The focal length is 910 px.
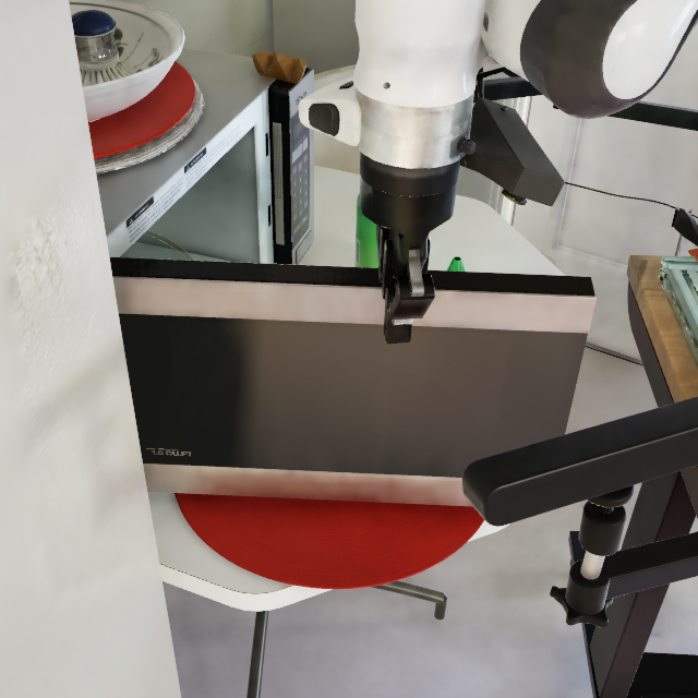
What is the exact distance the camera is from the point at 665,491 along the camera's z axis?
1.231m

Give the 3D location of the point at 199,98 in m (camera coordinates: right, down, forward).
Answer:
(-0.182, -0.303, 1.107)

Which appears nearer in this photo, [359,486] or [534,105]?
[359,486]

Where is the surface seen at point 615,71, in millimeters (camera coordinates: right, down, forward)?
(164, -171, 563)

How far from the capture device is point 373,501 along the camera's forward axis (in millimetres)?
974

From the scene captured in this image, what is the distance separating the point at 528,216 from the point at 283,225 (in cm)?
117.7

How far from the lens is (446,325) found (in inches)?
32.69

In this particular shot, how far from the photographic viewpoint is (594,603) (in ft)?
1.964

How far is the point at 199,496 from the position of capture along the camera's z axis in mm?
1006

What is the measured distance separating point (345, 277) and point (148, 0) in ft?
3.552

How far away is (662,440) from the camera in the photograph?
0.534 m

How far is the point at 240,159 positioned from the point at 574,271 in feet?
4.362

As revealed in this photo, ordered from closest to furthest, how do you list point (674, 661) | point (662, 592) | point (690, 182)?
point (662, 592), point (674, 661), point (690, 182)

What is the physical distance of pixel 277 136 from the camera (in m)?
1.201

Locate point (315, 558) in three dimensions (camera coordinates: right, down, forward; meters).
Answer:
(-0.034, 0.216, 0.941)

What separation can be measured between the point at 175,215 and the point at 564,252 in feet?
4.243

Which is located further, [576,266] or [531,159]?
[576,266]

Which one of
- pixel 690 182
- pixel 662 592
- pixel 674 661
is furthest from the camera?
pixel 690 182

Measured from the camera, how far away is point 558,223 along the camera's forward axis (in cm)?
228.1

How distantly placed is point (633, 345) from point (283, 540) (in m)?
1.612

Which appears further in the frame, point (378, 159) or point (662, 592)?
point (662, 592)

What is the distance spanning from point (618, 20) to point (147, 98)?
68.4cm

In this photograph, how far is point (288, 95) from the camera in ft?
3.809
